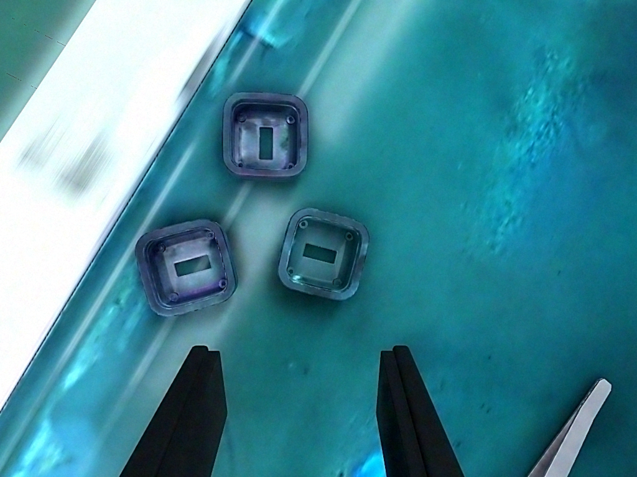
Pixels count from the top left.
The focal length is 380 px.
Question: How far from the open dark cap near 238,111 is the surface at 367,69, in centimeters? Leave out the unit.
Answer: 5.8

Question: What distance separates the dark square housing near 342,240 from the surface at 522,156, in centimeters? Leave out the unit.
Answer: 9.0

Question: I need to know: is the surface at 349,390 nearer the camera than the surface at 157,290 is?
Answer: no

Question: Report the depth value at the open dark cap near 238,111. I need it in centimeters. Leave out the unit.
Answer: 14.8

